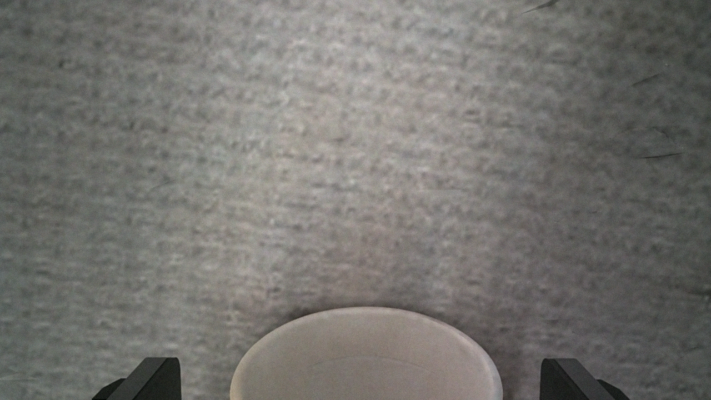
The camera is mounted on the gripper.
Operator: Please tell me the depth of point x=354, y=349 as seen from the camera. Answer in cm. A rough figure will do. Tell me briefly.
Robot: Depth: 20 cm.
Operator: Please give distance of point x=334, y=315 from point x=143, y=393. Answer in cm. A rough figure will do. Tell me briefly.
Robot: Estimated: 9 cm.
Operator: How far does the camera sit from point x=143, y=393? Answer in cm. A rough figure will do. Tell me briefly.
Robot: About 12 cm.
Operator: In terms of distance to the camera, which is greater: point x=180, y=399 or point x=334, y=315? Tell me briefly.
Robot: That's point x=334, y=315.
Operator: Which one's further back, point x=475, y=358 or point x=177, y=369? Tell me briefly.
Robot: That's point x=475, y=358.
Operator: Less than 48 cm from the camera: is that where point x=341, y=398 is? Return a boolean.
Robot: true
